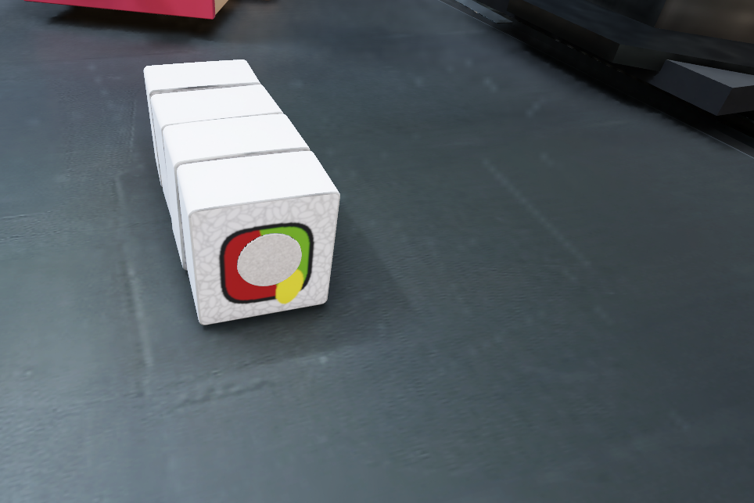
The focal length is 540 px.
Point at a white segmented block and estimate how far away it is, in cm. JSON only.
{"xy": [227, 213], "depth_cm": 12.5}
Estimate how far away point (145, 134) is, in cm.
22.7
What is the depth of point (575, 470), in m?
0.119
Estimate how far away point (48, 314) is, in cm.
14.6
